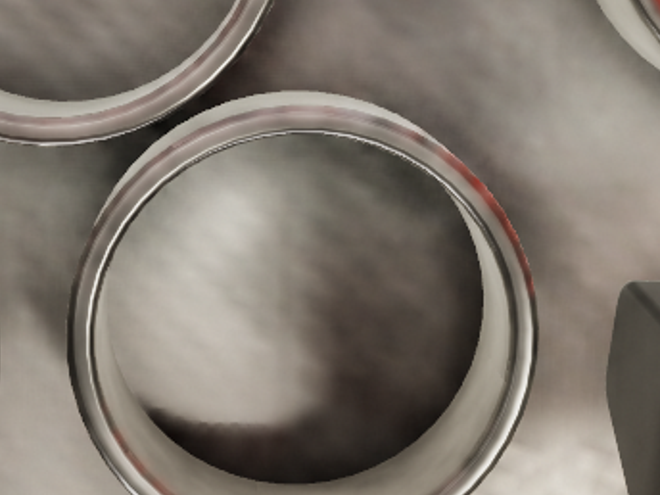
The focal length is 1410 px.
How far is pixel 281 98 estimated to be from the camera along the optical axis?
11.4cm

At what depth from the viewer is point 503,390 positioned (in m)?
0.115

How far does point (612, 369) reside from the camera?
0.370 ft

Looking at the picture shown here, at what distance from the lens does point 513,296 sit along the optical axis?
0.373ft

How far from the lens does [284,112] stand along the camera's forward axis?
10.9cm

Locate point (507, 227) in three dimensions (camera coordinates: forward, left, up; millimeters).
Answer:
(112, -14, 2)

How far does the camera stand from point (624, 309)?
0.360 feet

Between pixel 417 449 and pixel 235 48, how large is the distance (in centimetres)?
4.1

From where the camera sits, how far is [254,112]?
0.358 ft

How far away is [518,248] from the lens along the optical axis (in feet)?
0.370

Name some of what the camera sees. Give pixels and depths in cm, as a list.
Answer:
- silver metal ring (171, 484): 11.7 cm

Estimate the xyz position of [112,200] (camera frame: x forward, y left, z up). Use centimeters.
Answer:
(11.0, 1.7, 0.4)

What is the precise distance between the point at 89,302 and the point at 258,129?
0.063 ft
